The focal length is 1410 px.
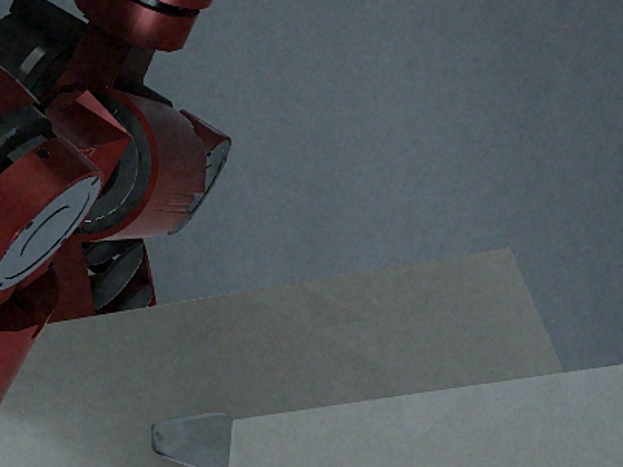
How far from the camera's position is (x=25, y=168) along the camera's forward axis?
1.540 feet

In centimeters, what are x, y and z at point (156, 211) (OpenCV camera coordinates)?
(-7.2, -1.0, 65.5)

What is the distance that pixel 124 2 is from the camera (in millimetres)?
747

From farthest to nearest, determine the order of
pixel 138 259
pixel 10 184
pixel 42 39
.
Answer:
pixel 138 259, pixel 42 39, pixel 10 184

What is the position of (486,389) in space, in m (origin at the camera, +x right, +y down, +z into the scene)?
(0.096, 0.086, 0.771)

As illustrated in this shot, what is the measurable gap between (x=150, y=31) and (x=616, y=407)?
1.071ft

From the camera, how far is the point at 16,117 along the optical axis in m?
0.479

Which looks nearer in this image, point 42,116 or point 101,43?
point 42,116

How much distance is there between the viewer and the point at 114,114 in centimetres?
62.0

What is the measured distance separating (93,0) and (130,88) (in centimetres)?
5.7

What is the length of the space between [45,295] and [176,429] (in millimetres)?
356

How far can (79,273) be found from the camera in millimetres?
1442

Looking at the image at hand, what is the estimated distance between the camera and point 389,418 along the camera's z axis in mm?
753

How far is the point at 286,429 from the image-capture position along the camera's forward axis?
74.3cm

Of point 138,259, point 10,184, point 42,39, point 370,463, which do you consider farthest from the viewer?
point 138,259

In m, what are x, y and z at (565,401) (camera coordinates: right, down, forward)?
(0.140, 0.093, 0.770)

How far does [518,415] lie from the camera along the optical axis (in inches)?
29.99

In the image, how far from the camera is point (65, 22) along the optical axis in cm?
79.2

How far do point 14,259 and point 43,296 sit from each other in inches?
1.55

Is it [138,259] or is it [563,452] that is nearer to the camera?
[563,452]

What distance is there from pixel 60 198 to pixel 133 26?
295mm

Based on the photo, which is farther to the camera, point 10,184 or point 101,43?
point 101,43

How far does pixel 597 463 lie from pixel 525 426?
0.142 feet
